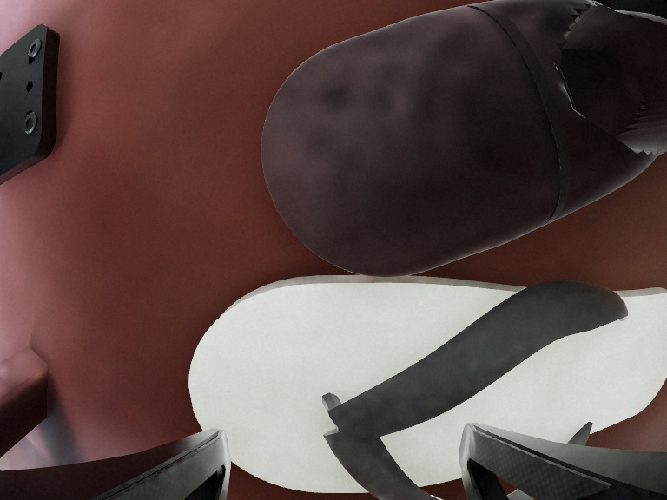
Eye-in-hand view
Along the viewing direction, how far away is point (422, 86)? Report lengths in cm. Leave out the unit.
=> 6.7
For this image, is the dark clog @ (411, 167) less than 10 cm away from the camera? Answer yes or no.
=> Yes
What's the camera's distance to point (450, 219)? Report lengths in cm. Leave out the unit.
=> 7.4
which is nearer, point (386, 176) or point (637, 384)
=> point (386, 176)
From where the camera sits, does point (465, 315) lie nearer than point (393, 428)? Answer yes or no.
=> No
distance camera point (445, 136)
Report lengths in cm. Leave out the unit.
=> 6.8
